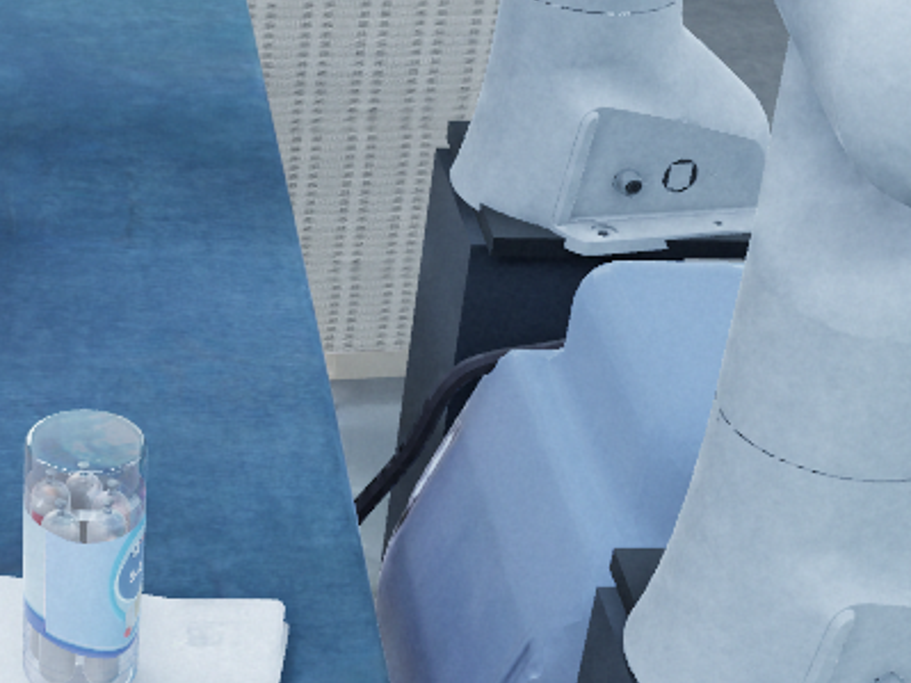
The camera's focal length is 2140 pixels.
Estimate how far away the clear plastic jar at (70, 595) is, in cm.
94.3
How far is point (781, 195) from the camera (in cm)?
88.2
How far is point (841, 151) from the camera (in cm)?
87.4
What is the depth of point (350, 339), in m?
2.543
